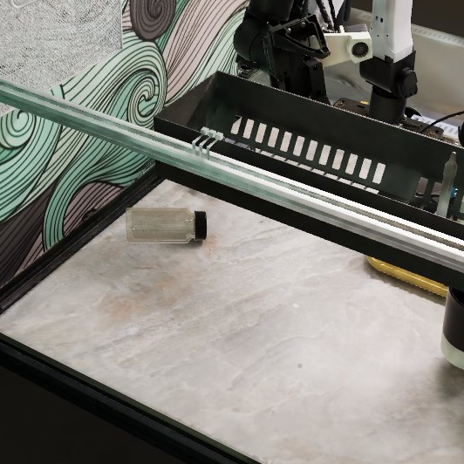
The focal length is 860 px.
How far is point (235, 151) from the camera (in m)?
0.723
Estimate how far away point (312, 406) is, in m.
1.004
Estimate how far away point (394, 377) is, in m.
1.049
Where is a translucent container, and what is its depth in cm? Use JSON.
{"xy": [163, 222], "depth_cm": 120.2}
